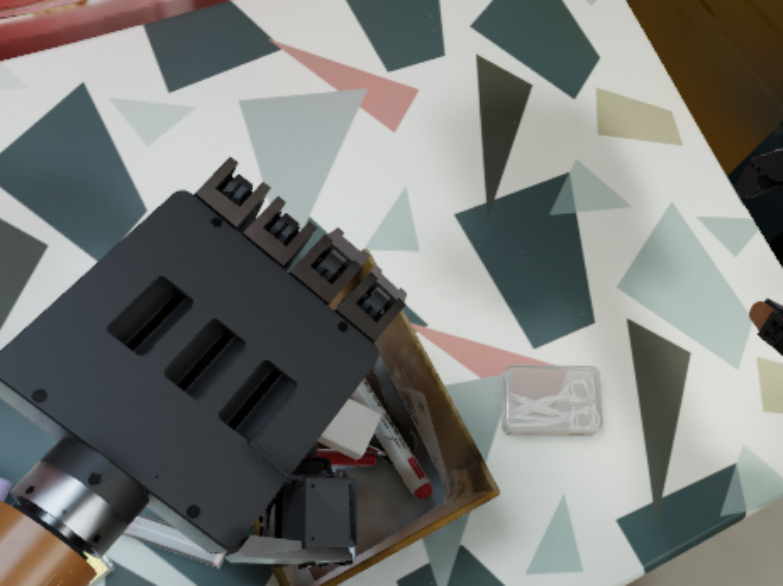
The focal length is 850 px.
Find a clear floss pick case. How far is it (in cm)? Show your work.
Location: (546, 403)
Edges: (502, 400), (601, 400)
Apparent size = 601 - 502 = 99 px
True size ≈ 8.3 cm
Depth = focal length · true size / apparent size = 850 · 8.3 / 99 = 71.3 cm
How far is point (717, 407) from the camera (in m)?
0.738
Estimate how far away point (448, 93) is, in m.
0.799
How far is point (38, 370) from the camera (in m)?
0.347
